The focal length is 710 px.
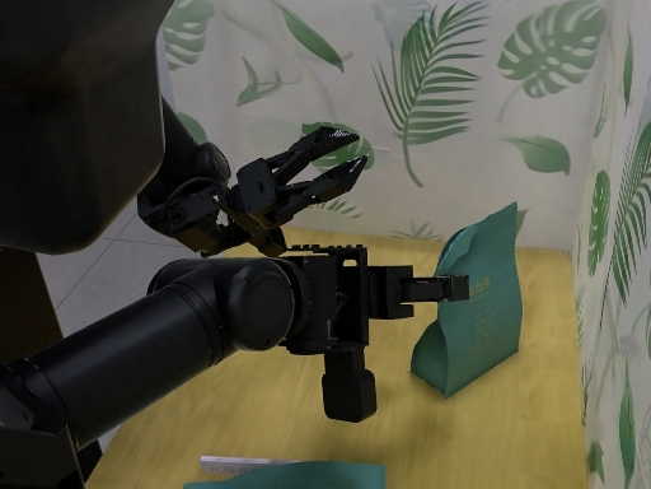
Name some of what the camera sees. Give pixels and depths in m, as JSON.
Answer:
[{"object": "teal tea bag pouch", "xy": [492, 287], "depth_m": 0.920}]

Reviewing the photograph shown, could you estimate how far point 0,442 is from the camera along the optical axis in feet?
1.259

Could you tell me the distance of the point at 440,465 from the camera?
84.9 cm

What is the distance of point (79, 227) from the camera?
52.1cm

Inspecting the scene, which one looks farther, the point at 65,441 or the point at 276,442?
the point at 276,442

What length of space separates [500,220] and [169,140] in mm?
450

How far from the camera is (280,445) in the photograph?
88.4 centimetres

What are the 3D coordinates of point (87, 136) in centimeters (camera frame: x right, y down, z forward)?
(-16.7, -7.5, 49.5)

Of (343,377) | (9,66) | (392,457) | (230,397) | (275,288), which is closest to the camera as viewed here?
(9,66)

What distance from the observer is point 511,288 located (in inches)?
37.05

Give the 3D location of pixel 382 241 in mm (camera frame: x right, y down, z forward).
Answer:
(100, -6, 1243)

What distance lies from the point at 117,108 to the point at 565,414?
0.677 meters

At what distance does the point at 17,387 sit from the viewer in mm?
449

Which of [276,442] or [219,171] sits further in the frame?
[219,171]

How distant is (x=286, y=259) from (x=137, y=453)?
15.42 inches

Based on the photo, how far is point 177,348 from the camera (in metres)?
0.521

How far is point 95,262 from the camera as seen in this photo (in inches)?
98.64

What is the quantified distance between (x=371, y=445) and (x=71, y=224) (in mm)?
510
